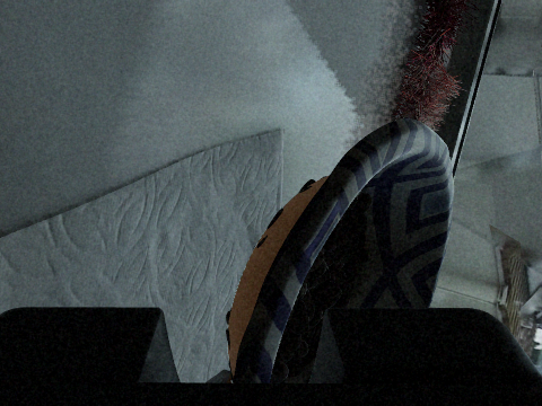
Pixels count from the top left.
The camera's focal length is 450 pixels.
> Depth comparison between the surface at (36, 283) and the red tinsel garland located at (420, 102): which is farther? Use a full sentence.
Of the two, the surface at (36, 283) and the red tinsel garland located at (420, 102), the farther is the red tinsel garland located at (420, 102).
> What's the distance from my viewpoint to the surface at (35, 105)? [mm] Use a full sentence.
The surface at (35, 105) sits 152 millimeters from the camera.
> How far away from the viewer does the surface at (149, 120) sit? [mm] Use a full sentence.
The camera sees the surface at (149, 120) at a depth of 203 millimeters.
